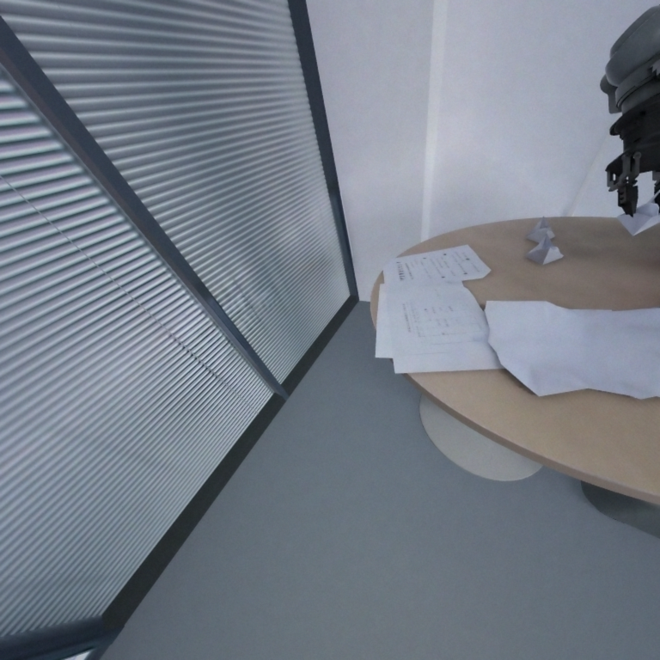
In terms of distance to the camera, which is greater: point <534, 290> or the creased sheet seen at <582, 344>?

Point <534, 290>

distance from camera to the white printed instruction sheet seen at <466, 267>?

60.9cm

Now find how far the white printed instruction sheet seen at <466, 267> is from the creased sheet seen at <582, 344>.

32.4cm

Tell me the distance from the camera to point <388, 271>.

69.1cm

How much is the distance from point <388, 271> to point <653, 326>?

53.2cm

How far from the camera would you say point <653, 326> is?

35.7cm

Estimate the distance from the camera to point <627, 73>.

39.3cm

